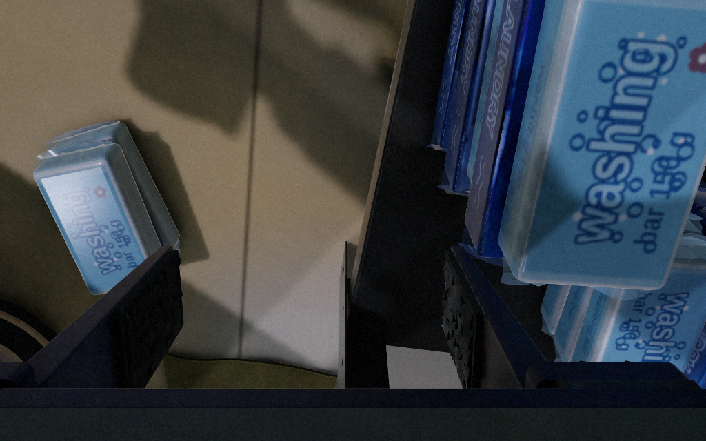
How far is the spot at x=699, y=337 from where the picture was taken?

33.7 cm

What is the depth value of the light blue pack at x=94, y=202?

40.6 cm

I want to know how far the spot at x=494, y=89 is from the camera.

22.4 cm

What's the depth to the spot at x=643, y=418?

8.9 cm

